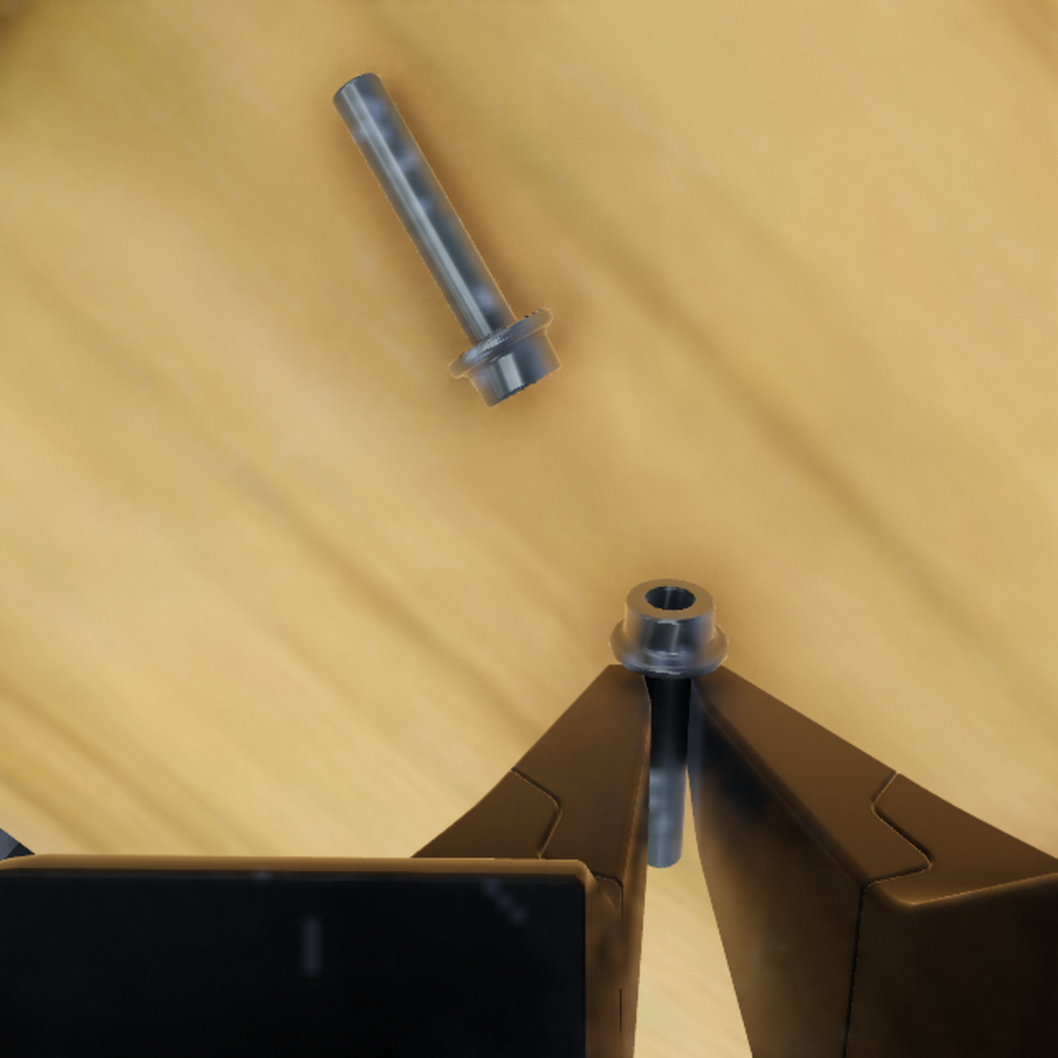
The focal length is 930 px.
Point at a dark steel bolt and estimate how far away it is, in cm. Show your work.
Pixel: (509, 344)
Opposite edges: (348, 81), (527, 388)
Apparent span = sqrt((527 - 348)**2 + (388 - 81)**2) = 355 px
Real span ~ 3.6 cm
Depth = focal length * real span / apparent span = 930 * 3.6 / 355 = 9.4 cm
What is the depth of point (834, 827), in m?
0.065
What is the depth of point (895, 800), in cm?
6.9
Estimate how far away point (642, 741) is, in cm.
8.2
